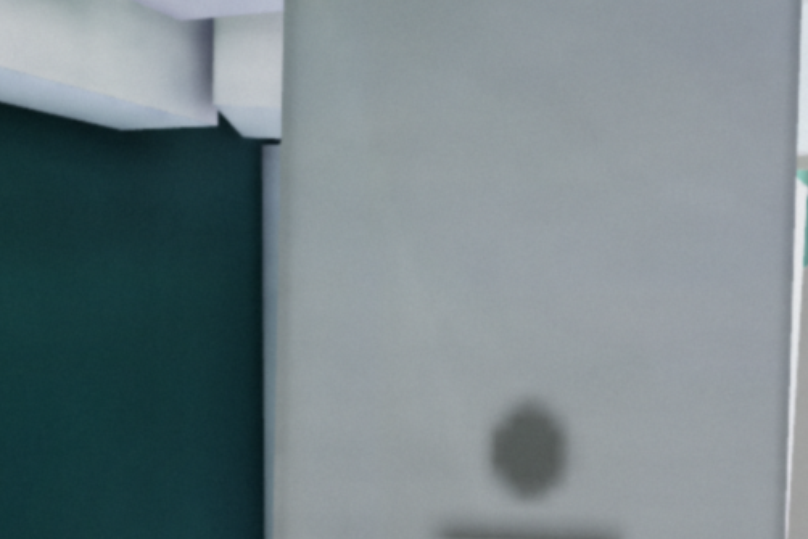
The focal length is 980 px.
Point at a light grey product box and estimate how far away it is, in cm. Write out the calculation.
Location: (596, 168)
Edges: (277, 363), (790, 373)
Size in the image = √((790 − 277)² + (373 − 363)²) = 513 px
Physical size ≈ 3.4 cm
Depth = focal length × physical size ÷ size in the image = 980 × 3.4 ÷ 513 = 6.5 cm
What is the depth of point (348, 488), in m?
0.065
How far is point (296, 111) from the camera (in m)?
0.065
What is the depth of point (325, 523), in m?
0.065
